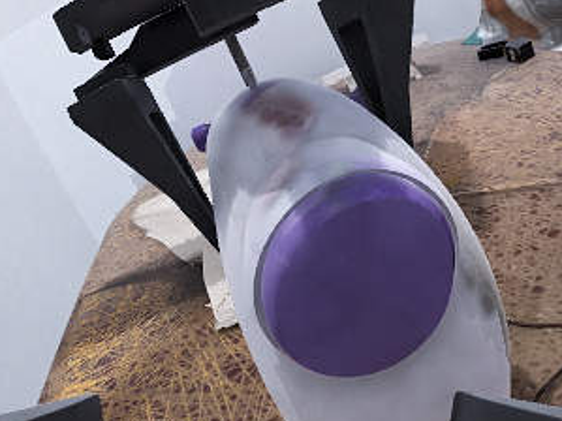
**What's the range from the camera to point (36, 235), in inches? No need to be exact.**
It's roughly 51 in from the lens.

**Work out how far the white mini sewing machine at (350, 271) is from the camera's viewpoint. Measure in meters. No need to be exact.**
The camera is 0.13 m from the white mini sewing machine at (350, 271).

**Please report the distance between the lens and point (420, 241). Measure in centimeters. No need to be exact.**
Looks like 13 cm.

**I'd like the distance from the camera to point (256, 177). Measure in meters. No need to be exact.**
Roughly 0.16 m.

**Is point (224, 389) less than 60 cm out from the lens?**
yes

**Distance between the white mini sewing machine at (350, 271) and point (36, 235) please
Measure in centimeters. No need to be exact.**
Straight line: 134 cm.

